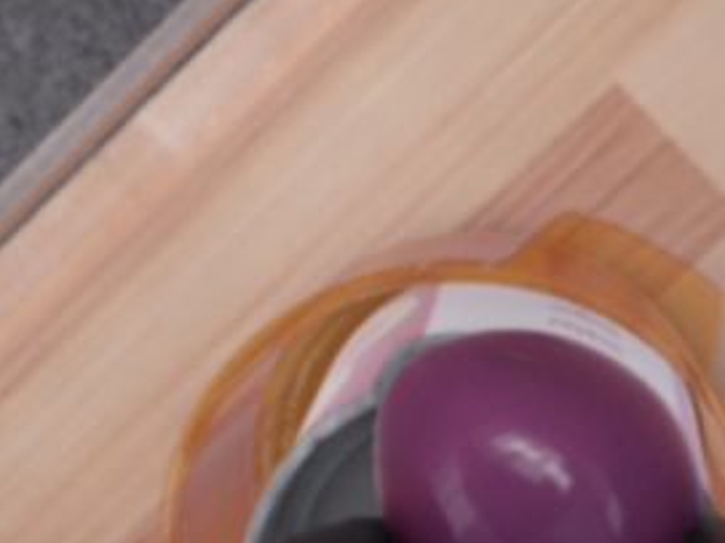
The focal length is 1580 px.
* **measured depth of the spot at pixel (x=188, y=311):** 26.7 centimetres
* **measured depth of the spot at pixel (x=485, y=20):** 24.9 centimetres
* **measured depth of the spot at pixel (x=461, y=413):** 16.8 centimetres
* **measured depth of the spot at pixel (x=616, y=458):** 16.6 centimetres
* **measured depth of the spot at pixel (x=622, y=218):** 25.4 centimetres
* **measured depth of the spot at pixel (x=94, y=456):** 27.6 centimetres
